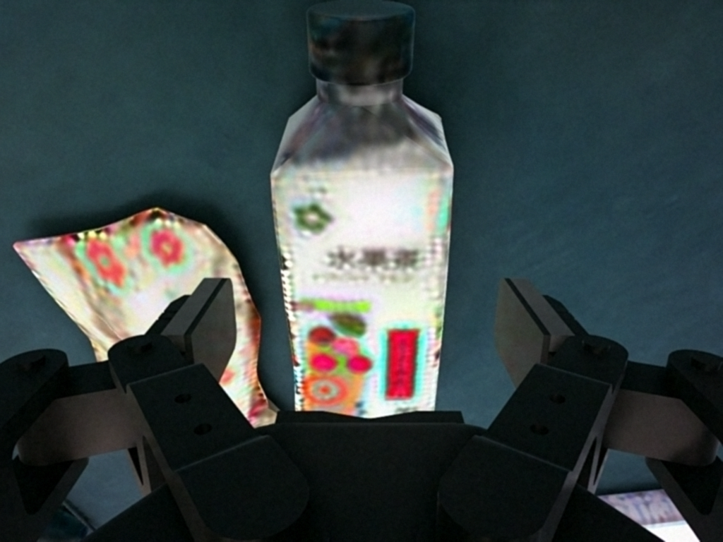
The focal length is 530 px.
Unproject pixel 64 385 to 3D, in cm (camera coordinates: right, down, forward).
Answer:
(-5.6, 2.2, 10.0)

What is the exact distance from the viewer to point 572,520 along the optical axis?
0.218ft

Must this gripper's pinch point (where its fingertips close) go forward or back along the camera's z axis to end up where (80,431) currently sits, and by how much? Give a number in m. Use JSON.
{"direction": "back", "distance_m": 0.052}

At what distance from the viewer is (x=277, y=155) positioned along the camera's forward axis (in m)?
0.167

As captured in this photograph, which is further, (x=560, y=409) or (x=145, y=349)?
(x=145, y=349)

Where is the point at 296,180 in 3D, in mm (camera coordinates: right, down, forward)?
(-19, -27, 160)

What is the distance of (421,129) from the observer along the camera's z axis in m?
0.162

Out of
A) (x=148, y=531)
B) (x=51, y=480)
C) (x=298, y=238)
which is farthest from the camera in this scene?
(x=298, y=238)

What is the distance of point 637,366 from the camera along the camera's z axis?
0.109 m

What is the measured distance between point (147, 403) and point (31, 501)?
3.6 cm

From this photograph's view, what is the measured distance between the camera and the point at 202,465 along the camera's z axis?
64mm

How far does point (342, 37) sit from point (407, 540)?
0.126m

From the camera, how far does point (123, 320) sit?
8.47 inches

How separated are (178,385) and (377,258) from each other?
102mm

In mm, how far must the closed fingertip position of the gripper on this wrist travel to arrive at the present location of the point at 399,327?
45

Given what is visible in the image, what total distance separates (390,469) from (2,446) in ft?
0.198

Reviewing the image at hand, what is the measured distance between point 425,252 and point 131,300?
0.119m

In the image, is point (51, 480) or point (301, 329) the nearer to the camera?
point (51, 480)

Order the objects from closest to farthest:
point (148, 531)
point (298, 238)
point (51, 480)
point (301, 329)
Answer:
point (148, 531) → point (51, 480) → point (298, 238) → point (301, 329)

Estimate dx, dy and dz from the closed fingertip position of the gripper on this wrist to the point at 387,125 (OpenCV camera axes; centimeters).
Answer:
(0.6, -5.3, 0.4)

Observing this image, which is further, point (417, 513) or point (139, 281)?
point (139, 281)

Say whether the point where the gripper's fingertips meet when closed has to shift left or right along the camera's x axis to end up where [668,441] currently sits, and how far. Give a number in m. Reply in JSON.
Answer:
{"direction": "right", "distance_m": 0.058}

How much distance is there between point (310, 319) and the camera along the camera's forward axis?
0.192 meters

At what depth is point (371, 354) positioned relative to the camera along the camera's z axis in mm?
203

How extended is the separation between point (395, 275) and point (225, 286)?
0.205 ft

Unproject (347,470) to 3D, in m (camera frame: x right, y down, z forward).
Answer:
(-0.002, 0.028, 0.075)

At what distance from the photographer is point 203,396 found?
8.1 cm
